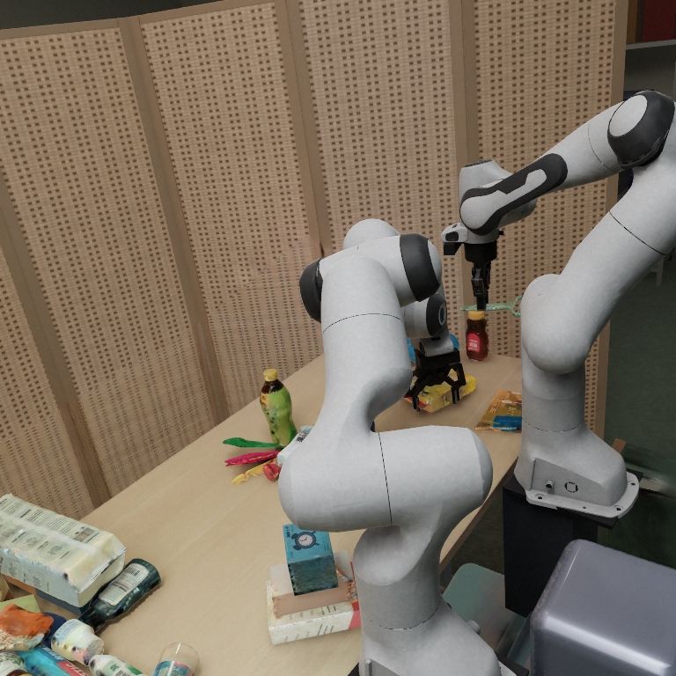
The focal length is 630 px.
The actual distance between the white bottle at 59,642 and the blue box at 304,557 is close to 41 centimeters.
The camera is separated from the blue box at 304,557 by 91 centimeters.
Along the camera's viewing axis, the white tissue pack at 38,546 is 103 centimeters out.
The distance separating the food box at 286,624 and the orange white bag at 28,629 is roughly 40 centimeters.
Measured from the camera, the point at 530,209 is 134 centimeters away.
